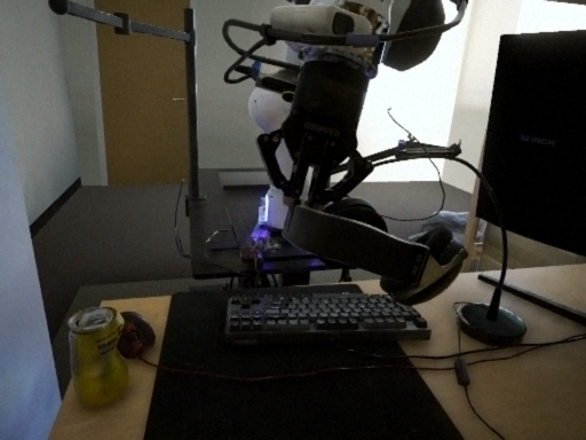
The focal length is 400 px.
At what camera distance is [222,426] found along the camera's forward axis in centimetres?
51.8

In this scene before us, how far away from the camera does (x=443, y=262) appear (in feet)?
1.36

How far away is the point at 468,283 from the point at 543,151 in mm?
329

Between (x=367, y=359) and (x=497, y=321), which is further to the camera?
(x=497, y=321)

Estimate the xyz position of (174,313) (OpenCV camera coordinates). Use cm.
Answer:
(-22.4, 17.7, 75.8)

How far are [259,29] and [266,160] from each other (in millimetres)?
122

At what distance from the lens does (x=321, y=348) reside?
2.226 ft

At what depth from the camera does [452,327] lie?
30.13 inches

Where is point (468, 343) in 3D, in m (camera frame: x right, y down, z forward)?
(0.316, 0.221, 0.719)

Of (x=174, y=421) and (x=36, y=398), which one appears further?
(x=36, y=398)

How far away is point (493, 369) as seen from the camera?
65.4cm

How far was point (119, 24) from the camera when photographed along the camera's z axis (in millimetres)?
1054

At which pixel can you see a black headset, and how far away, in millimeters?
[414, 272], 371 millimeters

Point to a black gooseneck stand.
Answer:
(486, 323)

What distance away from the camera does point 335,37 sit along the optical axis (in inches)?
12.69

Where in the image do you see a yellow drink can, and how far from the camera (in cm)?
(90,379), 52.1 cm

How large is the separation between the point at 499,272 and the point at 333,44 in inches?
34.72

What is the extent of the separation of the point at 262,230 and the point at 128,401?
2.057ft

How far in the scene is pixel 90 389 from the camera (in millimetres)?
526

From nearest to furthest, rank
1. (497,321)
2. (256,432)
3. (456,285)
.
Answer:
(256,432) < (497,321) < (456,285)
